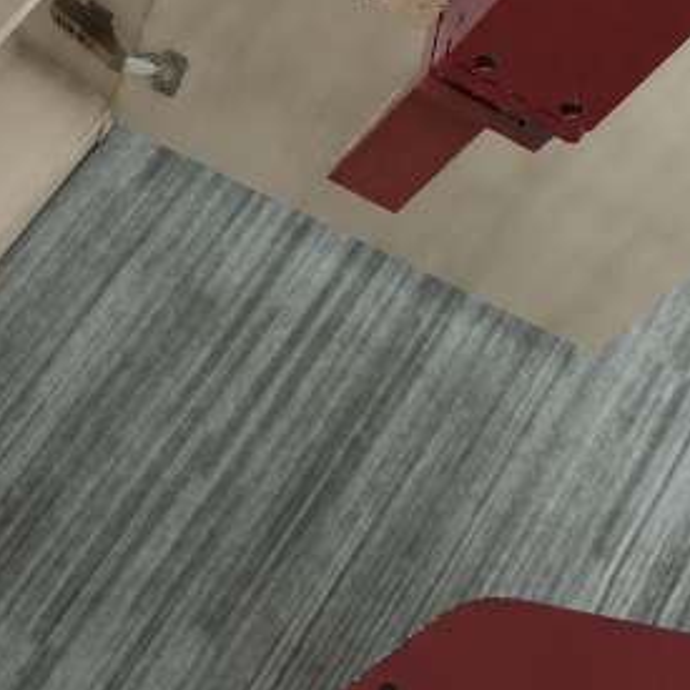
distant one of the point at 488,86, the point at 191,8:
the point at 191,8
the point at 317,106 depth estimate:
1.3m
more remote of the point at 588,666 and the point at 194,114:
the point at 194,114
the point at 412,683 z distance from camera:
1.2m
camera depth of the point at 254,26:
1.3m
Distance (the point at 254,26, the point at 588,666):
0.5m
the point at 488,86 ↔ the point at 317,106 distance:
0.9m
